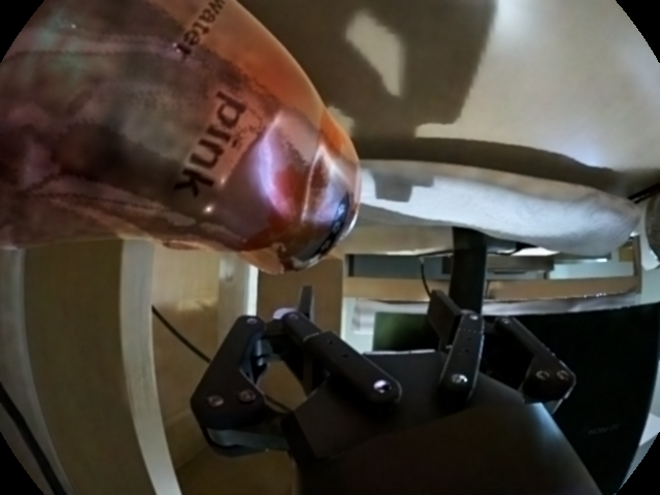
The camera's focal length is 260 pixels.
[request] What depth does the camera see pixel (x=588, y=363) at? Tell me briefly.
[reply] Measured from the camera, pixel (x=588, y=363) is 244 mm away.
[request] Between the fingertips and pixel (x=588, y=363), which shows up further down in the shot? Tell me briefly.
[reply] Pixel (x=588, y=363) is further down in the shot.
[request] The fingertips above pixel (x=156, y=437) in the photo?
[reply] Yes.
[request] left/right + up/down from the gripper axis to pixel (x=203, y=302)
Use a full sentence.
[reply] It's 284 mm to the left and 160 mm down in the gripper's frame.
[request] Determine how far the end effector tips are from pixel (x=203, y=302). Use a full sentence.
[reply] Measured at the fingertips, my distance to pixel (x=203, y=302) is 429 mm.
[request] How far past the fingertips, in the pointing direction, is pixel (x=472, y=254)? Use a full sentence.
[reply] The remaining forward travel before the fingers are even with pixel (x=472, y=254) is 80 mm.
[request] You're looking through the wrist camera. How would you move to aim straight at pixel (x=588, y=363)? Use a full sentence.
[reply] Depth aside, aligning with pixel (x=588, y=363) needs a move of 397 mm to the right and 173 mm down.
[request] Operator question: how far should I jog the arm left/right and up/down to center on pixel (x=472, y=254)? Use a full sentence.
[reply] For the TCP to aim directly at pixel (x=472, y=254), the required in-plane correction is 124 mm to the right and 4 mm up.
